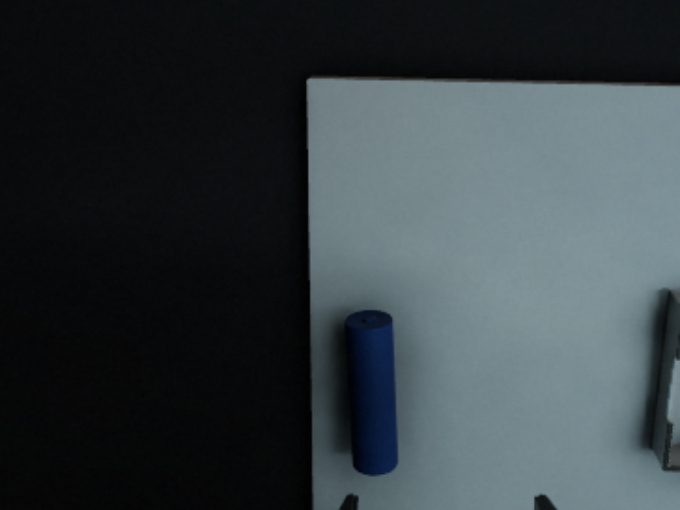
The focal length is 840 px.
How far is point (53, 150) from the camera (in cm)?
25.2
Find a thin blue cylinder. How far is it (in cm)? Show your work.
Location: (378, 363)
Edge pixels: (368, 310), (377, 476)
Size in pixels = √((377 - 368)² + (476 - 310)²) = 166 px
Real size ≈ 5.2 cm
Depth = focal length · real size / size in pixels = 840 · 5.2 / 166 = 26.3 cm
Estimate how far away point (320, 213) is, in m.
0.250
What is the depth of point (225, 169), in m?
0.253
